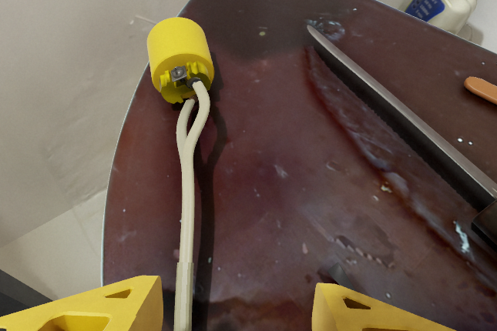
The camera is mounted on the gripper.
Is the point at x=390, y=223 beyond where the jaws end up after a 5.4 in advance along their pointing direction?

No.

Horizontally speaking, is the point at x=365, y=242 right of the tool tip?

Yes.

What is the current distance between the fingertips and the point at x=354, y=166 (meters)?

0.107 m.

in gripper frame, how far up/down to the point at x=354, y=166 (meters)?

Down by 0.013 m.

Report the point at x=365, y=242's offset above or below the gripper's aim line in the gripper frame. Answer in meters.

Down by 0.032 m.

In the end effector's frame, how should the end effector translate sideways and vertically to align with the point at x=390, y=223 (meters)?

Right by 0.062 m, down by 0.027 m.

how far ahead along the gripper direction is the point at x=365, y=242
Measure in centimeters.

6.1 cm.

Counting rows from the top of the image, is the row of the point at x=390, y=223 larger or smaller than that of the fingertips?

Smaller.

